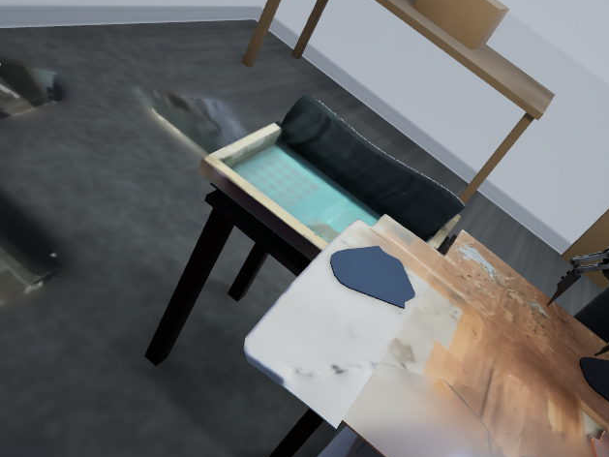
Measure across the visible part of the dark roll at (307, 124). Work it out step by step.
Actual size ≈ 13.3 cm
Opposite edges: (289, 147), (324, 104)
Apparent size = √((324 - 289)² + (147 - 104)²) = 55 px
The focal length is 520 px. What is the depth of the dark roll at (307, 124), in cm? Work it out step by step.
Depth = focal length × actual size / apparent size = 520 × 13.3 / 55 = 125.7 cm
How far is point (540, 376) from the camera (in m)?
0.716
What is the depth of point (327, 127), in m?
1.219
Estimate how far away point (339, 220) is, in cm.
114.6
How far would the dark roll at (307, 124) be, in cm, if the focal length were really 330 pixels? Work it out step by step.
Depth = focal length × actual size / apparent size = 330 × 13.3 / 55 = 79.8 cm
